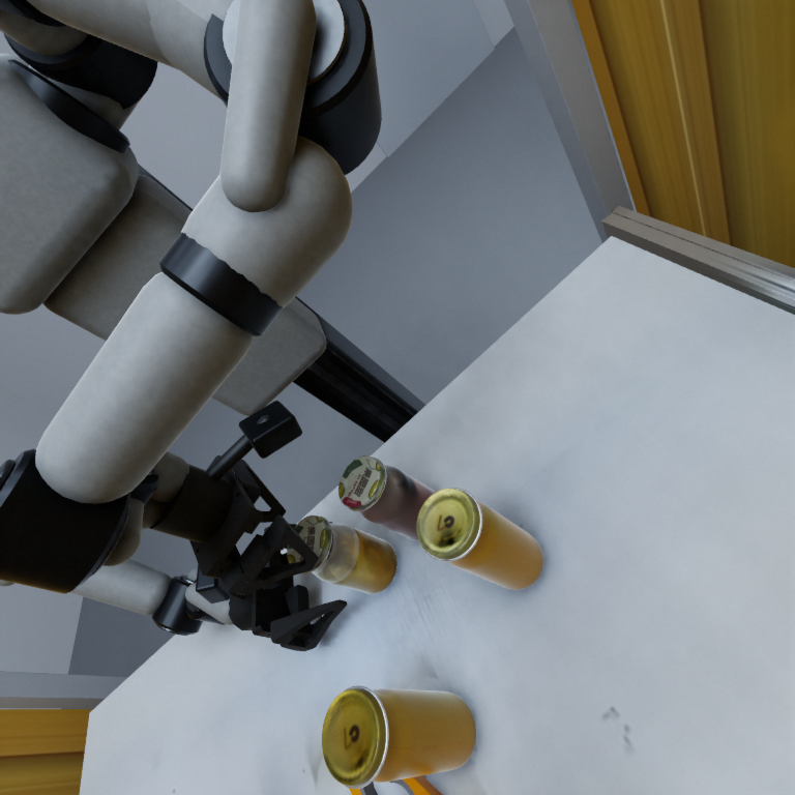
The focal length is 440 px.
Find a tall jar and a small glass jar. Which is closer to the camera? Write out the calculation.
Tall jar: pixel (415, 715), depth ≈ 33.8 cm
Small glass jar: pixel (356, 561), depth ≈ 47.2 cm
Comparison: 33.8 < 47.2
Closer: tall jar
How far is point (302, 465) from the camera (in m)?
1.943
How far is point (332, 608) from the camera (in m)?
0.476
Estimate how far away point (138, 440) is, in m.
0.228
